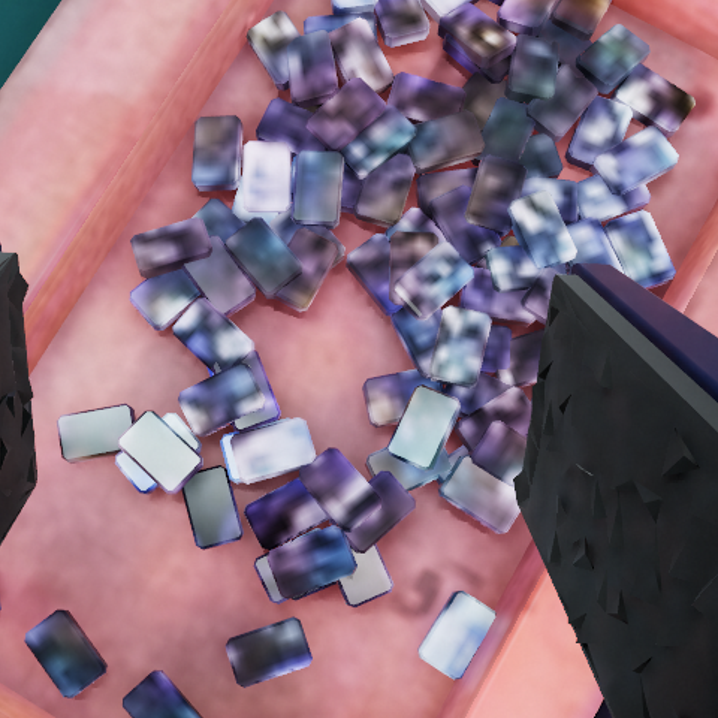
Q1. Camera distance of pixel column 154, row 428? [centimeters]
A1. 15 centimeters or so.

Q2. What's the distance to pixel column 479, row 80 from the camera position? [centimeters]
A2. Roughly 18 centimeters from the viewpoint.

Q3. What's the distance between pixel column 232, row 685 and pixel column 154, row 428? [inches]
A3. That's roughly 2 inches.

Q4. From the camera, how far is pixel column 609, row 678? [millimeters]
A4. 67 millimeters, roughly.

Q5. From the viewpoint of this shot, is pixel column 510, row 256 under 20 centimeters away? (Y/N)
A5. Y.

